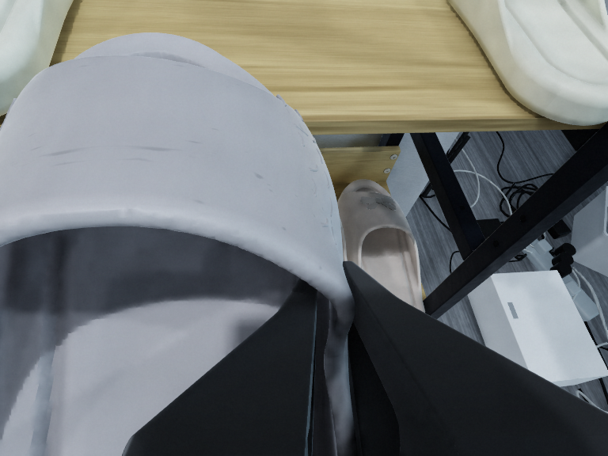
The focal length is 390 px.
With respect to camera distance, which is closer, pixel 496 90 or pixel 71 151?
pixel 71 151

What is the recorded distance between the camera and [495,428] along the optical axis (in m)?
0.04

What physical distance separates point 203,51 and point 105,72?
57mm

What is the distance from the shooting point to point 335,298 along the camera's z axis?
0.274 ft

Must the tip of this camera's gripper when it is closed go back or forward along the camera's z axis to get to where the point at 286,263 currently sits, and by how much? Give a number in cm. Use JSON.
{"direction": "back", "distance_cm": 3.9}

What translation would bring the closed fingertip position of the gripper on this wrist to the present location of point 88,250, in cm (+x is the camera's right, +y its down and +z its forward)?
(-7.6, -0.9, 1.0)

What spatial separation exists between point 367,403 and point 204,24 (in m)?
0.27

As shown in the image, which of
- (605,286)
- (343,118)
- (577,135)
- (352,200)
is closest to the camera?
(343,118)

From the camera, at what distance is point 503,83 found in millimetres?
284

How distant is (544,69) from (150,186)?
0.27 meters

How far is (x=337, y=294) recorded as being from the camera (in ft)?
0.27

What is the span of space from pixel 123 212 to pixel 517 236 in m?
0.39

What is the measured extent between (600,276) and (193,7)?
1.48 metres

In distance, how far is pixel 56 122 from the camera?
0.09 metres

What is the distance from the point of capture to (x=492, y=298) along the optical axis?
105.6 centimetres

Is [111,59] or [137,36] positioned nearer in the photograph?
[111,59]

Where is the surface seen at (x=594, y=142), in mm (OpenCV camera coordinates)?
(218, -64, 293)

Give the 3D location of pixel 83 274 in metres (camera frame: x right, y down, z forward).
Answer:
(-0.068, 0.014, 0.121)

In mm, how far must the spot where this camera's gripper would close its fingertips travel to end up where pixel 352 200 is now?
496

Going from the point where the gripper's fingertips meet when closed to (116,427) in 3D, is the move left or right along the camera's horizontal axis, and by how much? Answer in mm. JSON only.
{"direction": "left", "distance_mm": 55}

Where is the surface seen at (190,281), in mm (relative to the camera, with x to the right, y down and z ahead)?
(-36, 17, 125)

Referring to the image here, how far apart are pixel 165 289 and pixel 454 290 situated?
0.43m

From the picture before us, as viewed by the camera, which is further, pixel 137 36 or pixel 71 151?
pixel 137 36

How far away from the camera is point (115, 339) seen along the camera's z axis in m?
0.11

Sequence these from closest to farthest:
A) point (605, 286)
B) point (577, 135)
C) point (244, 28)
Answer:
1. point (244, 28)
2. point (577, 135)
3. point (605, 286)

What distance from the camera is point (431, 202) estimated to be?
135.2 cm

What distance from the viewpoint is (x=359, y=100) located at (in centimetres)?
25.2
